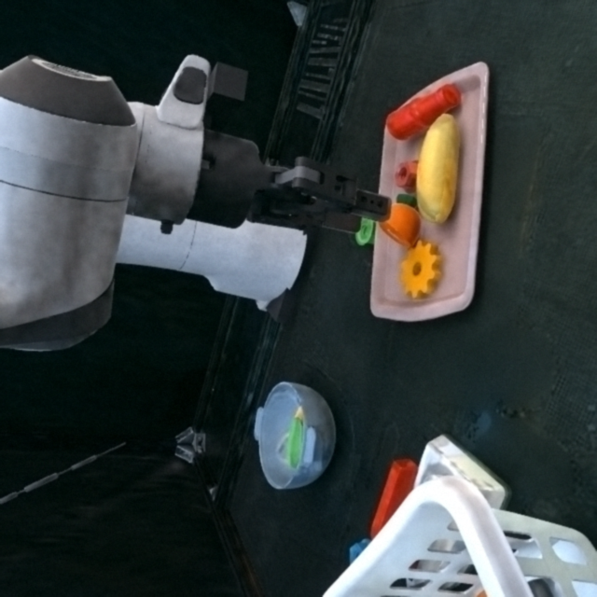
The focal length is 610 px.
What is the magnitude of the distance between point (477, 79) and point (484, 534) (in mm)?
382

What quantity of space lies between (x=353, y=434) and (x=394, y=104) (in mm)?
355

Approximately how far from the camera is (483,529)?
30.2 cm

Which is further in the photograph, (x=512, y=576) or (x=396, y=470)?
(x=396, y=470)

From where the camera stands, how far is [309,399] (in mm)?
646

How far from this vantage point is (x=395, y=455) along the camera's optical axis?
0.56m

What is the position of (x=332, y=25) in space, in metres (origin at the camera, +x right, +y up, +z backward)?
(0.047, 0.375, -0.832)

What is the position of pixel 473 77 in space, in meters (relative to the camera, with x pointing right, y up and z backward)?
(0.151, 0.191, -0.524)

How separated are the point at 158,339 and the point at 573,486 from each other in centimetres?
73.8

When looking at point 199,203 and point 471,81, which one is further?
point 471,81

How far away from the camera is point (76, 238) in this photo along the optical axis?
1.197ft

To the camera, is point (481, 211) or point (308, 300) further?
point (308, 300)

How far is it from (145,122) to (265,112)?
550mm

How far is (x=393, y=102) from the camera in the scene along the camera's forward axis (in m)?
0.66

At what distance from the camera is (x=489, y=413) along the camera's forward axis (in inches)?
18.34

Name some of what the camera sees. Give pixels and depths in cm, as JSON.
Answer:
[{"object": "red toy", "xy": [415, 112], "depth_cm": 56.1}, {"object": "yellow gear", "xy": [422, 279], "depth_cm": 54.5}, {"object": "pot", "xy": [270, 423], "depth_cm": 72.6}, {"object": "orange toy", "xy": [406, 228], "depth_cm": 55.5}, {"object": "yellow toy", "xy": [441, 142], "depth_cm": 52.0}]

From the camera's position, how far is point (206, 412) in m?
1.05

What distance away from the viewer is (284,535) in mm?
735
